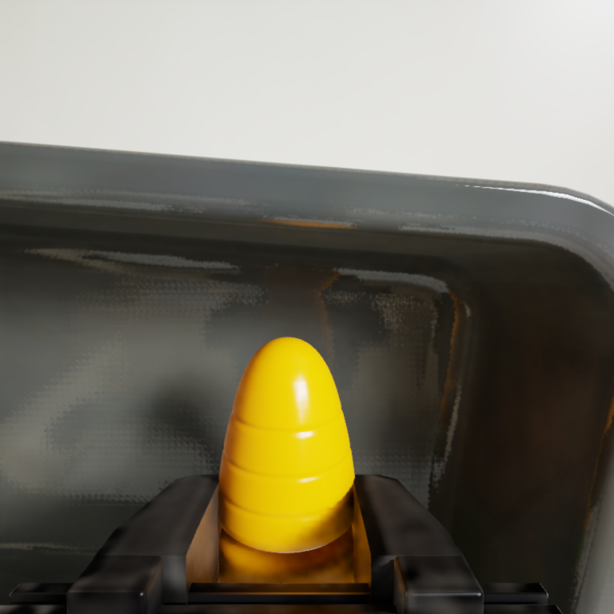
- For this photo, is pixel (224, 581) or pixel (149, 13) closer to the camera? Format: JSON
- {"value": "pixel (149, 13)"}
- How far from the camera would you say the carrot seen at (300, 469) is in millimeters? Format: JSON
- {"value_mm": 114}
- Pixel (97, 471) is how far from the camera in millimeters? Format: JSON
- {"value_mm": 189}
